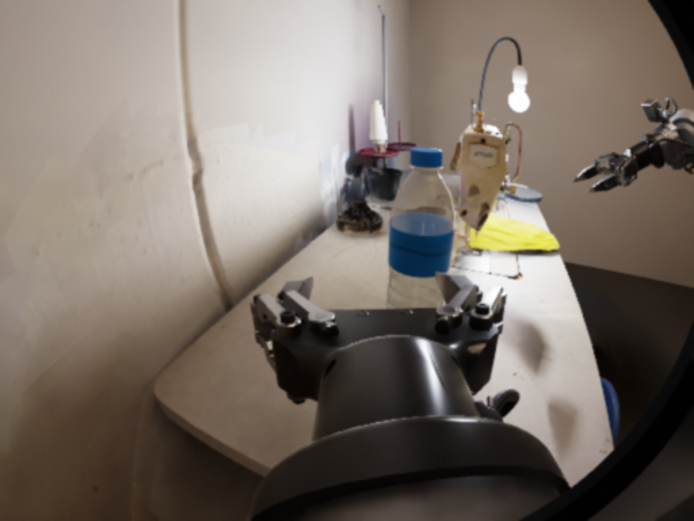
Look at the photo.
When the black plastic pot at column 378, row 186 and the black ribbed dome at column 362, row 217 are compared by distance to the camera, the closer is the black ribbed dome.
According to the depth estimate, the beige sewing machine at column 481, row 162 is 49.4cm from the camera.
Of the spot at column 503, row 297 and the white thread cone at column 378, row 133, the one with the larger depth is the white thread cone at column 378, row 133.
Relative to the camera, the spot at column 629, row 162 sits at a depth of 41.6cm.
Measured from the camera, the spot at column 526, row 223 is 73.1cm away.
